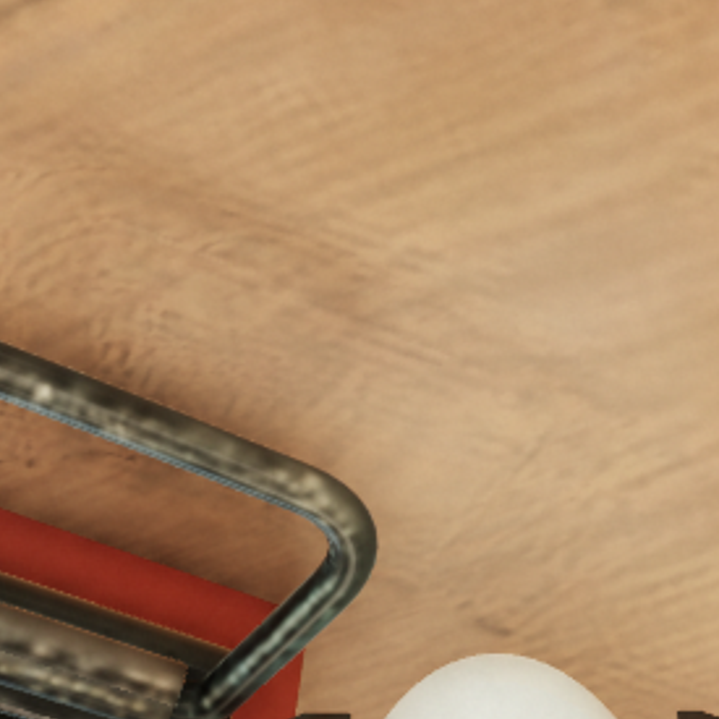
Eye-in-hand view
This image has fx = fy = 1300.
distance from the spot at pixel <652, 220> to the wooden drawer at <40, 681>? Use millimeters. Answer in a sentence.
A straight line from the spot at pixel <652, 220> to the wooden drawer at <40, 681> would be 131 mm long.
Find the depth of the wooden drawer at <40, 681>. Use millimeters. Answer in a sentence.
The photo places the wooden drawer at <40, 681> at a depth of 226 mm.
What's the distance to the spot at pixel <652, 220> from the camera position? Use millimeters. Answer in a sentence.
From the look of it, the spot at pixel <652, 220> is 224 mm from the camera.
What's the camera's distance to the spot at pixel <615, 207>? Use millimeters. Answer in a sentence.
The spot at pixel <615, 207> appears at a camera distance of 223 mm.
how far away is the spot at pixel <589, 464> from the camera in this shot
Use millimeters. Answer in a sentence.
Along the camera's viewing axis, the spot at pixel <589, 464> is 252 mm out.
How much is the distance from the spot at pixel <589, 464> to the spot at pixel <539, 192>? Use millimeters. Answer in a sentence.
The spot at pixel <589, 464> and the spot at pixel <539, 192> are 59 mm apart.
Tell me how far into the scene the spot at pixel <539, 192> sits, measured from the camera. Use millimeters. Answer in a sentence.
Along the camera's viewing axis, the spot at pixel <539, 192> is 223 mm out.
